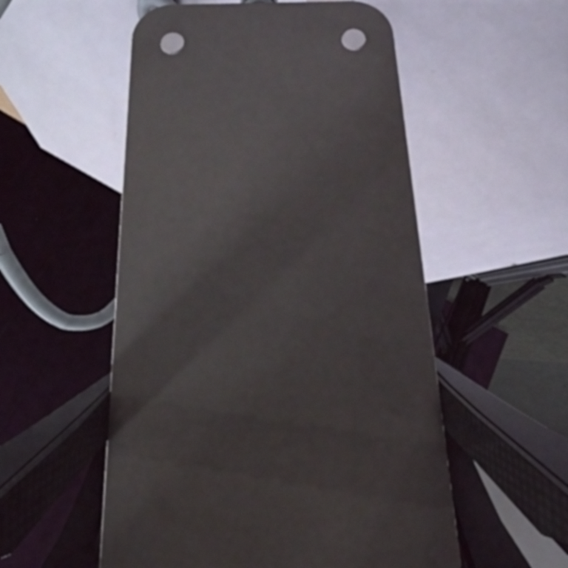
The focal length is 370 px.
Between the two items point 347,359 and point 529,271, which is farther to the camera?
point 529,271

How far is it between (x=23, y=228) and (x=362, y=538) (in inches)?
64.50

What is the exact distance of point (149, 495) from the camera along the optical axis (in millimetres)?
74

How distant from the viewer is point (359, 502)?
0.243 feet

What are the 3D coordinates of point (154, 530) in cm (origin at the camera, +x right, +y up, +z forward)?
(-2.5, -4.8, 7.2)

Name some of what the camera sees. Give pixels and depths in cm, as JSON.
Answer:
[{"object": "grey power cord", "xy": [39, 299], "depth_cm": 16.8}]

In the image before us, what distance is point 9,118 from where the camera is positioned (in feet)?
4.639

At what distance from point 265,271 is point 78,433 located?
0.154ft

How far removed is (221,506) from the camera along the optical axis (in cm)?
7.3

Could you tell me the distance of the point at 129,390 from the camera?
0.078m

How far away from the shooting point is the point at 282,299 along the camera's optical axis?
3.26 inches

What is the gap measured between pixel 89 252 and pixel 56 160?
377mm

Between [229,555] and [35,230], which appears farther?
[35,230]

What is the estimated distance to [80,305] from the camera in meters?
1.353

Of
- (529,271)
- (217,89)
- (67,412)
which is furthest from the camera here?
(529,271)

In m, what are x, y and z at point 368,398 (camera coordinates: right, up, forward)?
(0.018, -0.024, 0.078)

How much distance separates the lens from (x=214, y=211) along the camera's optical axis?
3.43 inches
